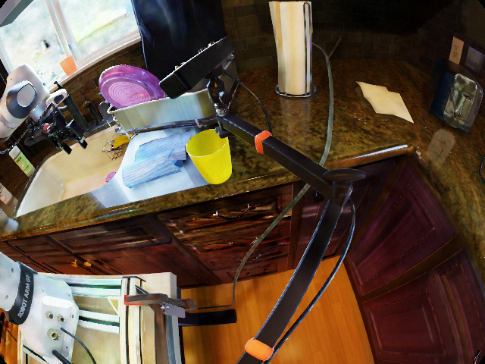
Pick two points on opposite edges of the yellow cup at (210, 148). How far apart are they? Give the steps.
True size ≈ 10.3 cm
Opposite edges: (200, 132), (228, 178)
Apparent size = √((228 - 200)² + (178 - 132)²) = 54 px
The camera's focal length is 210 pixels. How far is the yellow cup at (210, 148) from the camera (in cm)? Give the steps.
Depth = focal length × true size / apparent size = 210 × 10.3 / 54 = 40.1 cm
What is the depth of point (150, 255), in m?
0.616
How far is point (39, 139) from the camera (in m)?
0.339
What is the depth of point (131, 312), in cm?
28.3
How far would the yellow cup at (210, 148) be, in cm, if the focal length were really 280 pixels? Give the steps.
Depth = focal length × true size / apparent size = 280 × 10.3 / 54 = 53.4 cm
